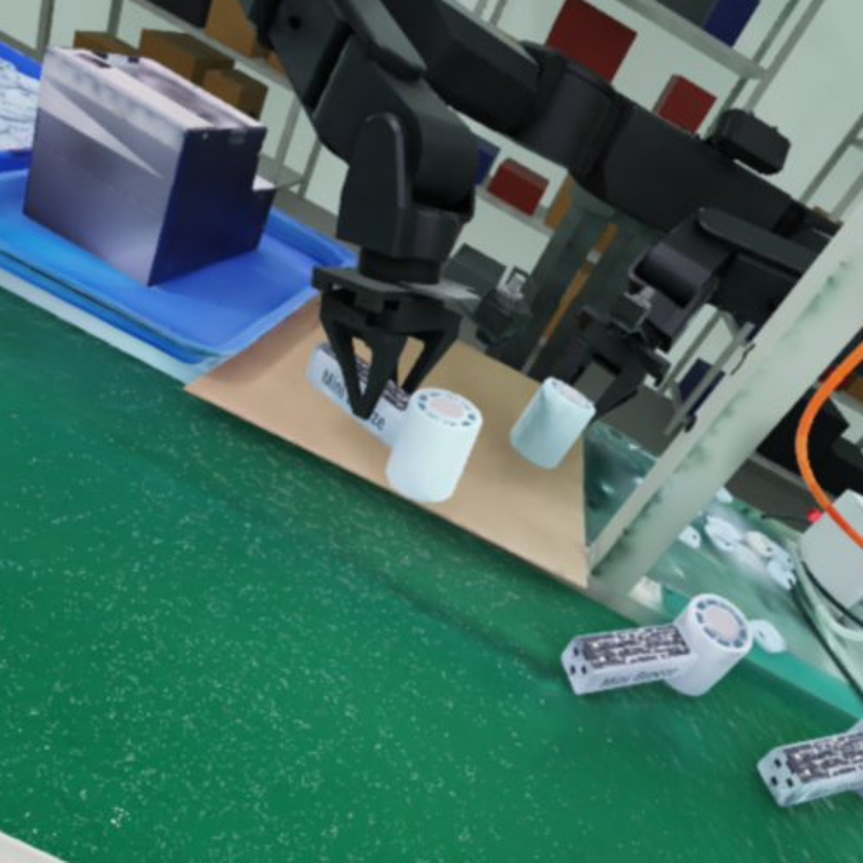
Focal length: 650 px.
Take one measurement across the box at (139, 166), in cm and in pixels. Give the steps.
Physical size ≈ 18.0 cm
Opposite edges: (90, 253), (189, 81)
Size in the image = sqrt((189 - 90)^2 + (253 - 81)^2) = 198 px
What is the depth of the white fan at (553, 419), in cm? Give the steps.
Physical size ≈ 7.3 cm
Opposite edges: (527, 458), (574, 390)
Size in the image = sqrt((574 - 527)^2 + (458 - 390)^2) = 83 px
Depth = focal length * physical size / size in the image = 650 * 7.3 / 83 = 57.2 cm
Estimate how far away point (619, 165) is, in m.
0.808
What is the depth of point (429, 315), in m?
0.445
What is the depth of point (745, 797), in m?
0.461
